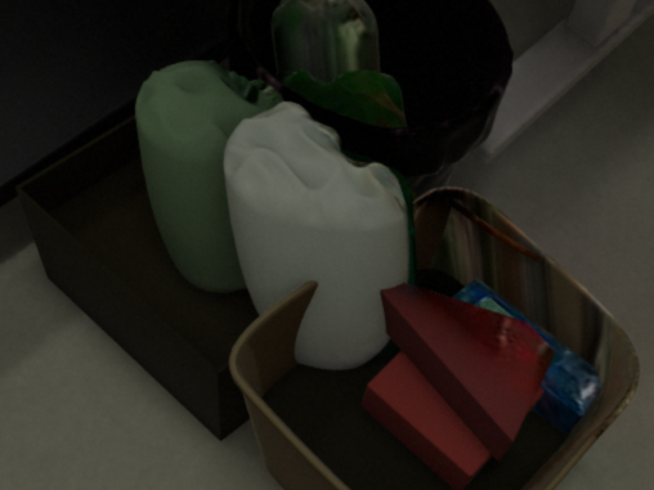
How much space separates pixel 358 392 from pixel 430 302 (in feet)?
0.39

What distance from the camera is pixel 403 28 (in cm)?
99.9

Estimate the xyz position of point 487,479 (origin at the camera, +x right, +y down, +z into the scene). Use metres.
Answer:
(0.138, 0.201, 0.820)

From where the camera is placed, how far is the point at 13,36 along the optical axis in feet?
3.27

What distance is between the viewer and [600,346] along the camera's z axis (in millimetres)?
804

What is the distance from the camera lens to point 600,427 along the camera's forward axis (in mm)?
733

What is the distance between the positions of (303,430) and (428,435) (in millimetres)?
112

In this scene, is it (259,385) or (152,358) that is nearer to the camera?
(259,385)

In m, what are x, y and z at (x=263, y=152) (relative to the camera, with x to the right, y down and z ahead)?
(-0.047, -0.071, 0.754)

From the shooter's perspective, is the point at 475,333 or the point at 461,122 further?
the point at 461,122

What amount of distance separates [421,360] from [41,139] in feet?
1.37

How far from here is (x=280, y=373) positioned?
0.86m

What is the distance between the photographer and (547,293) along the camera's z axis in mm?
829

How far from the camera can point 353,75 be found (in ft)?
3.09

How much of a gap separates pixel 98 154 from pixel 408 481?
414 millimetres

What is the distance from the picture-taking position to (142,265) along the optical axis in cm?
92.1

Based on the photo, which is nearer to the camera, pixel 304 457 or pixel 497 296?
pixel 304 457
